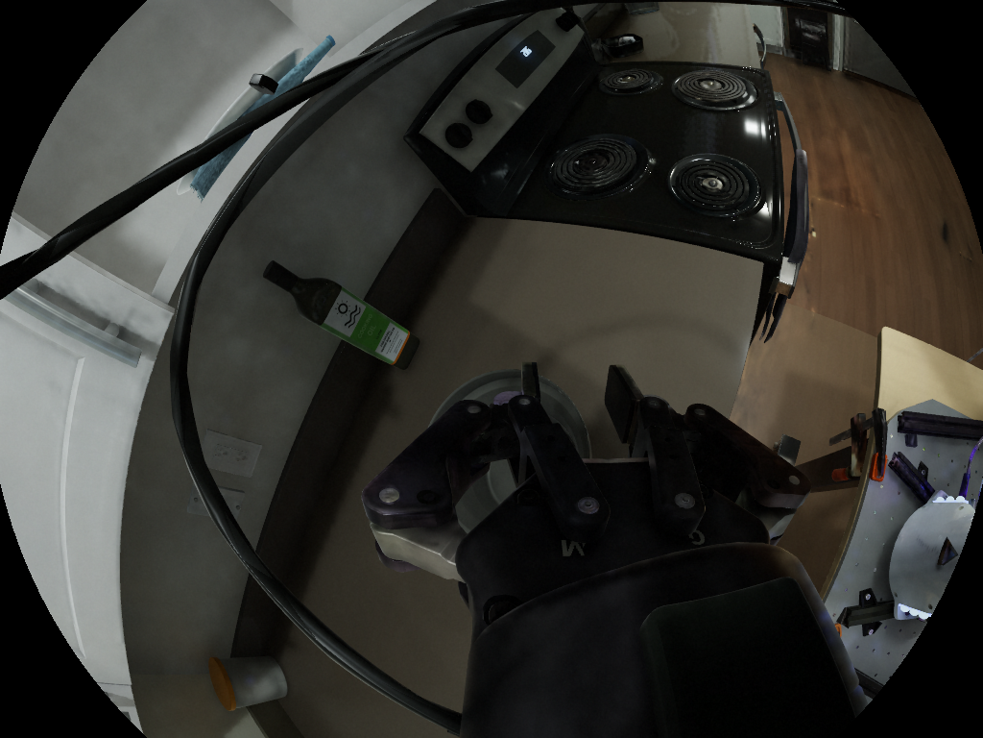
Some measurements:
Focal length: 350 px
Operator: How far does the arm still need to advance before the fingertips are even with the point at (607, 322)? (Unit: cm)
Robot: about 33.7 centimeters
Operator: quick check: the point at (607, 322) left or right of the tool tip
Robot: right
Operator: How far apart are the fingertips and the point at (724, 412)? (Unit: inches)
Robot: about 13.2 inches
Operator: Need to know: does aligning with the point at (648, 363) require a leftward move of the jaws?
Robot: no
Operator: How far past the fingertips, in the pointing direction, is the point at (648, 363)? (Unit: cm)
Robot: about 26.6 centimeters
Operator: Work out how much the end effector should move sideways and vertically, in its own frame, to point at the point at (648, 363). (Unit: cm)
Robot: right 16.4 centimeters, down 10.6 centimeters
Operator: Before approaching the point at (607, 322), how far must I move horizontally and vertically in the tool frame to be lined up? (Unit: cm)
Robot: right 11.7 centimeters, down 7.1 centimeters
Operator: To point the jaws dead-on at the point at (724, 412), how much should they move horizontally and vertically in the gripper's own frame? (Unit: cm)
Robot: right 25.1 centimeters, down 13.2 centimeters
